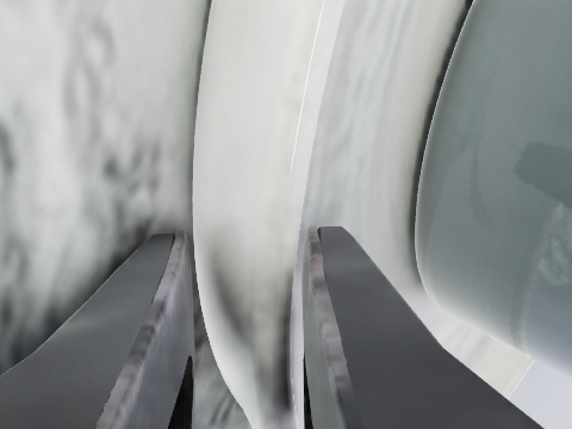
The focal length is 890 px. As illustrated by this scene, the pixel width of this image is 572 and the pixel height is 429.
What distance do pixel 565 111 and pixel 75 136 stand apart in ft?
0.209

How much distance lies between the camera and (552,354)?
13.6cm

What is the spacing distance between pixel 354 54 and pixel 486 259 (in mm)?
41

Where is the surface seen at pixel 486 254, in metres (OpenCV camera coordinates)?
(0.029, 0.006, 0.128)

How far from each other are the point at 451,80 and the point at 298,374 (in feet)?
0.149

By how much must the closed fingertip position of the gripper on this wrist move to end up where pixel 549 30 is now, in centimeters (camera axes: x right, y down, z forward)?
(3.8, -3.1, 1.3)

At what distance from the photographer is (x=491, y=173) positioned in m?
0.122

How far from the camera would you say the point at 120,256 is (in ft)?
0.312

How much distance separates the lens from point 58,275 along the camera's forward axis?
0.289 feet

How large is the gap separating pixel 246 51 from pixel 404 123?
4.6cm

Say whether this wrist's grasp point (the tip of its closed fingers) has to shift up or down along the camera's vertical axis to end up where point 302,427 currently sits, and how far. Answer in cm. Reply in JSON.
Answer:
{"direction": "down", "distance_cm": 2.3}

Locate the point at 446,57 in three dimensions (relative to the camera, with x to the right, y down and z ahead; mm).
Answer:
(23, -22, 128)

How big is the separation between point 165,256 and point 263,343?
1.3 cm

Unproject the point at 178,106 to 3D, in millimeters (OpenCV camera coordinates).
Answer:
(-11, -11, 94)

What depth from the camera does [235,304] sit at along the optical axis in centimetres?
9.5

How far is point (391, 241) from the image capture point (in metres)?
0.138

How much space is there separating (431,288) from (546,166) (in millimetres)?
35

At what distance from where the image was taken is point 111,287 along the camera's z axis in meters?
0.080

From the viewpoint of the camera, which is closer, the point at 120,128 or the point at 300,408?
the point at 120,128

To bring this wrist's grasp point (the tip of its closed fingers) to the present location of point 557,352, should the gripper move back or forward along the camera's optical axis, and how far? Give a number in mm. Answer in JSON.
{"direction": "forward", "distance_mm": 32}

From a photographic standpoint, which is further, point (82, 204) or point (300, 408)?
point (300, 408)

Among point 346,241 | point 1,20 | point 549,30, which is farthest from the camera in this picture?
point 549,30

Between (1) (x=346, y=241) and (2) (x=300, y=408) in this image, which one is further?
(2) (x=300, y=408)

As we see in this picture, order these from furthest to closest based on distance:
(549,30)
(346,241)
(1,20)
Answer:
(549,30) > (346,241) > (1,20)

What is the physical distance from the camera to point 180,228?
103mm

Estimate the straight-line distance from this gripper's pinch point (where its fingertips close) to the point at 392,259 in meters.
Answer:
0.044

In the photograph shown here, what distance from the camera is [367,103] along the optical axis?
11.2 cm
